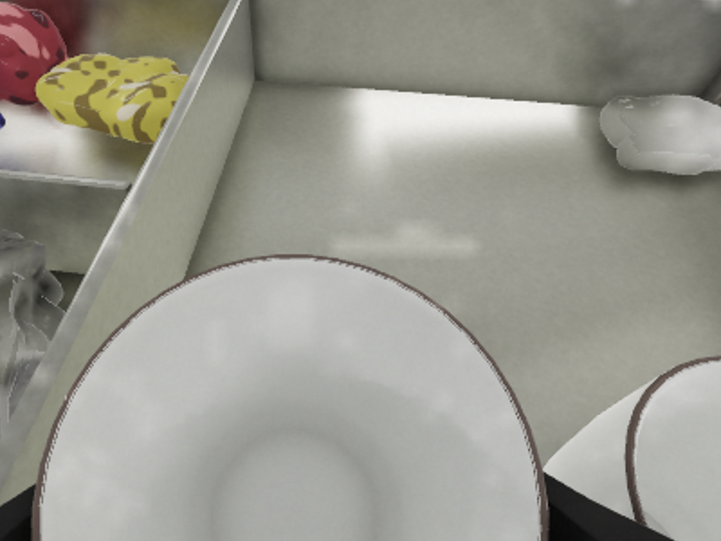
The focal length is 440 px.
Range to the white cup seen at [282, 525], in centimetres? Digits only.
12.5
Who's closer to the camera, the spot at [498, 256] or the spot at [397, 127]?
spot at [498, 256]
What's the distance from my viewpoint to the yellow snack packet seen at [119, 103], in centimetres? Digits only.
24.9
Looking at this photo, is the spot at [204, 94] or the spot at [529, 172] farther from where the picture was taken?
spot at [529, 172]
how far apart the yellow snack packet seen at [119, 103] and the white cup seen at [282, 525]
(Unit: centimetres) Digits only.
24.7
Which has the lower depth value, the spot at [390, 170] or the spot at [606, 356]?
spot at [606, 356]
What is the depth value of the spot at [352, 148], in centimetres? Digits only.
28.7
